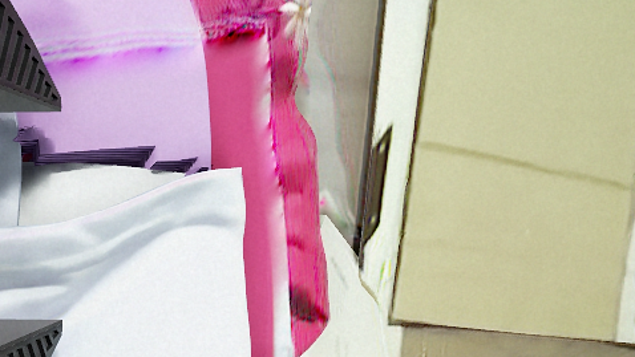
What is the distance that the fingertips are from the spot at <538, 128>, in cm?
~24.7 centimetres
